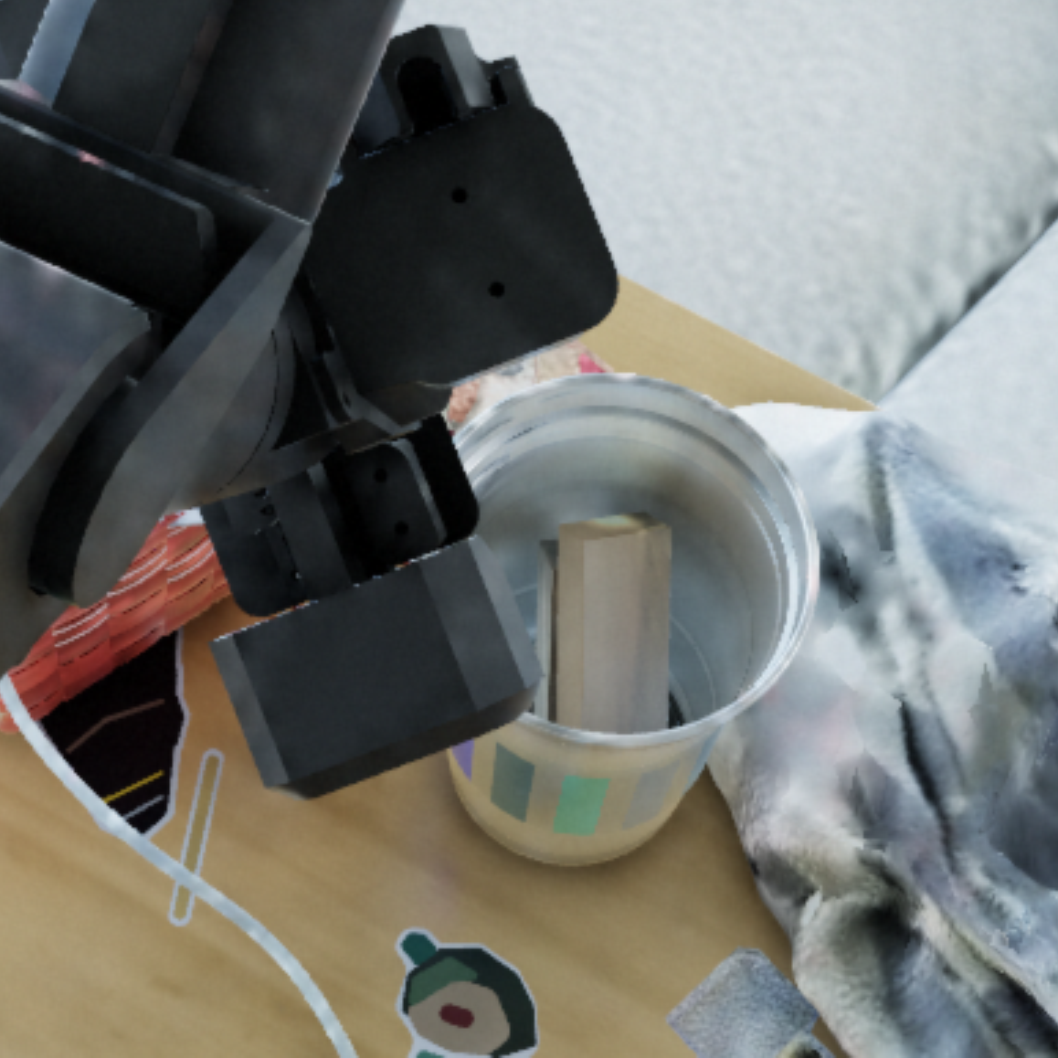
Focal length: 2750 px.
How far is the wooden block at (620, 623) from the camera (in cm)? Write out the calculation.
Real size ≈ 2.8 cm
Edge pixels: (556, 622), (668, 624)
Size in pixels = sqrt((668 - 556)^2 + (624 - 622)^2) = 112 px
Depth = focal length * real size / size in pixels = 2750 * 2.8 / 112 = 68.7 cm
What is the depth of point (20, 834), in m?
0.72
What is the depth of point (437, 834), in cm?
73.5
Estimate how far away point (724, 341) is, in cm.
82.6
